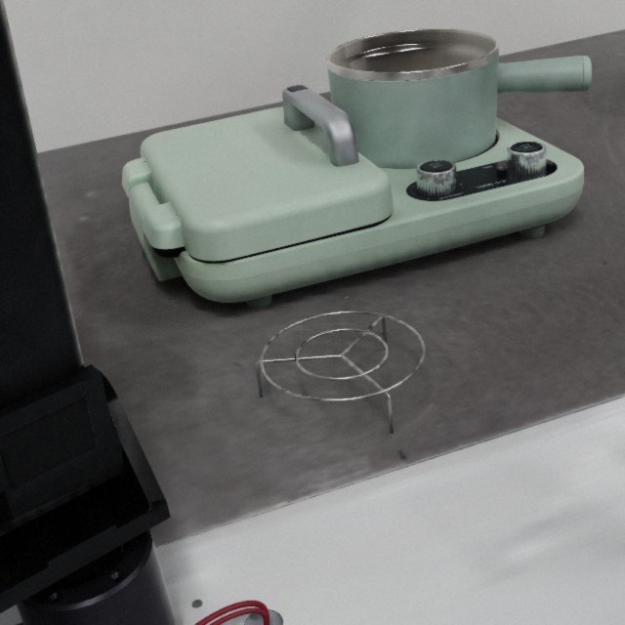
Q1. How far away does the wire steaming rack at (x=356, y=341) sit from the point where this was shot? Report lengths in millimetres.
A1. Roughly 604 millimetres.

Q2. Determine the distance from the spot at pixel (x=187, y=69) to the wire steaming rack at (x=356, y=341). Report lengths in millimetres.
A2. Around 686 millimetres, point to point.

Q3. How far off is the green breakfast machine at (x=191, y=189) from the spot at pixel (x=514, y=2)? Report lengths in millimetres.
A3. About 784 millimetres apart.

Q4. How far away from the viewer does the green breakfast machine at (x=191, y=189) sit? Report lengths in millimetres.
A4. The depth is 714 millimetres.

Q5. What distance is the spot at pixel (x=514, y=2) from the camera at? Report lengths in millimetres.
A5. It's about 1296 millimetres away.

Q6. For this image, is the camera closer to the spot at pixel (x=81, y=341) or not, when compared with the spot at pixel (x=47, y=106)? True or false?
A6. true

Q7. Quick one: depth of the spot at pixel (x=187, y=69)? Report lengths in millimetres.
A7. Roughly 1169 millimetres.

